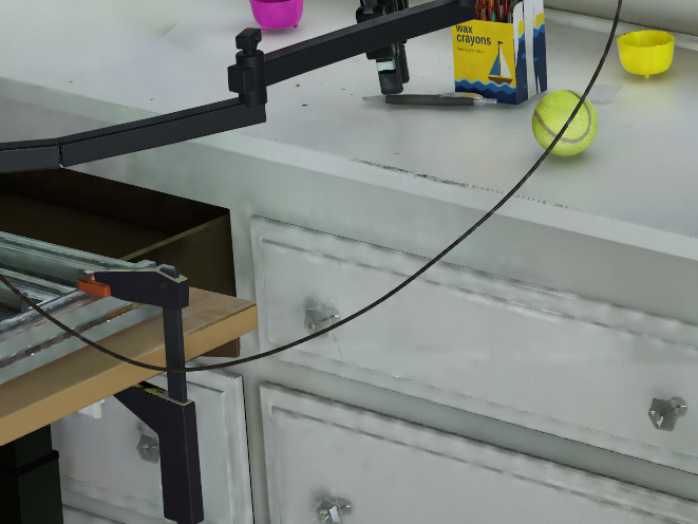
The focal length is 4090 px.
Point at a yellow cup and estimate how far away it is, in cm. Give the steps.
Pixel: (638, 59)
Opposite edges: (618, 54), (672, 54)
Size in the image = 672 − 618 = 54 px
Actual size ≈ 5.4 cm
Distance from the camera = focal length × actual size ÷ size in the image = 4090 × 5.4 ÷ 54 = 409.0 cm
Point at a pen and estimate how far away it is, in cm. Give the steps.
Pixel: (393, 99)
Opposite edges: (362, 98), (497, 98)
Size in the image = 497 − 362 = 135 px
Actual size ≈ 13.7 cm
Distance from the camera = focal length × actual size ÷ size in the image = 4090 × 13.7 ÷ 135 = 415.1 cm
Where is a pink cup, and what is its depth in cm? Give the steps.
Pixel: (265, 10)
Opposite edges: (252, 10), (302, 5)
Size in the image = √((302 − 252)² + (10 − 5)²) = 50 px
Actual size ≈ 5.3 cm
Distance from the camera = focal length × actual size ÷ size in the image = 4090 × 5.3 ÷ 50 = 433.5 cm
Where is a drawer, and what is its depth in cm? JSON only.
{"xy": [502, 343], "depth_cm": 386.3}
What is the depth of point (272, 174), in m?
4.02
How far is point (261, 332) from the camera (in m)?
4.08
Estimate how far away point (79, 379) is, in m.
3.55
